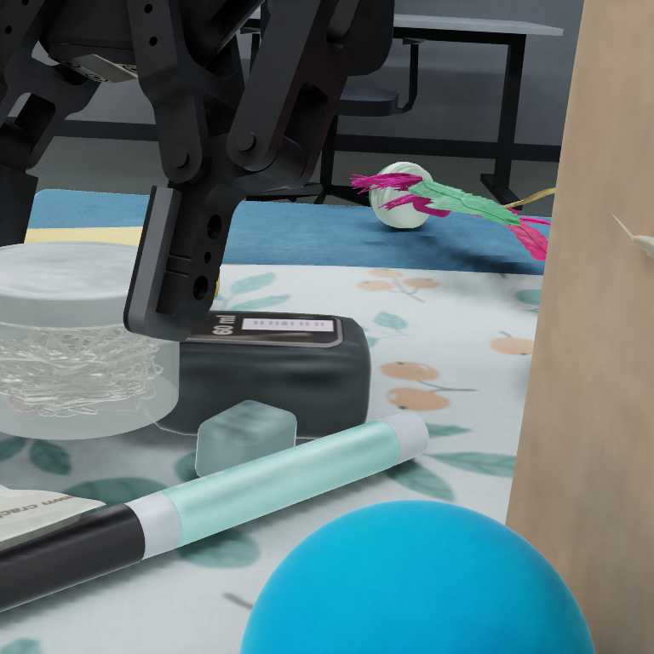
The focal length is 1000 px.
Question: Of the point at (421, 651) and the point at (231, 441), which has the smaller depth?
Answer: the point at (421, 651)

Question: The point at (541, 596) or the point at (562, 392): which one is farther away from the camera?
Answer: the point at (562, 392)

Question: Which is closest to the camera between the point at (272, 330) and the point at (111, 240)?
Answer: the point at (272, 330)

Question: Compute the depth of the point at (394, 650) in camera coordinates. Use millimeters.
Answer: ~148 mm

